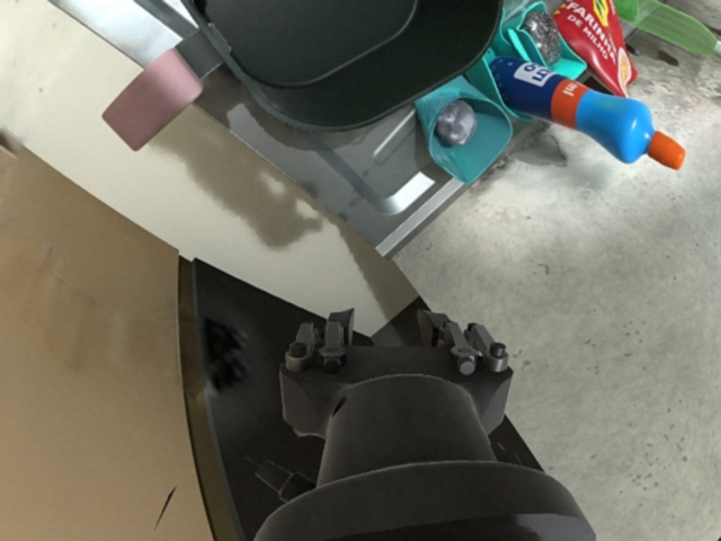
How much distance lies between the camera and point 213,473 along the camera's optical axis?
0.673 metres

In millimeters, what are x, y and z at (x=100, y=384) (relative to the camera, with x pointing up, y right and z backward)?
(-270, -612, -549)

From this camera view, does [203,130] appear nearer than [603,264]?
No

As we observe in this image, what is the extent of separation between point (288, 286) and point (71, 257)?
1.086 meters

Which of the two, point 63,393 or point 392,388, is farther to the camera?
point 63,393

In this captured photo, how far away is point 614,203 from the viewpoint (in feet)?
1.017

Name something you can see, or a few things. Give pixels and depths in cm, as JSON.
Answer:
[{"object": "blue cleaner bottle", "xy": [604, 124], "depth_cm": 21.6}]

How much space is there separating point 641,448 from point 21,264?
120.1cm

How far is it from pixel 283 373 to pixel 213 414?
88.2 centimetres

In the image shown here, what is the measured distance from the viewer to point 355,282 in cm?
183.3

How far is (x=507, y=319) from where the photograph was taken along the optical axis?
13.70 inches

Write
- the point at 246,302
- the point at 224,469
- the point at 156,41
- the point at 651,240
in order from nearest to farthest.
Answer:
the point at 156,41
the point at 651,240
the point at 224,469
the point at 246,302

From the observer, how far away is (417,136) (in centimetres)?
38.2

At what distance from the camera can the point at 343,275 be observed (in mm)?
1752

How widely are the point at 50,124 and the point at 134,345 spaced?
0.830 meters

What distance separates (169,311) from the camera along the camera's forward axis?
0.942 metres

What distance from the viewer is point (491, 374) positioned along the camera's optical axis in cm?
11.2

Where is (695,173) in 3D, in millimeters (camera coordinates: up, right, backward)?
(129, 442, -242)
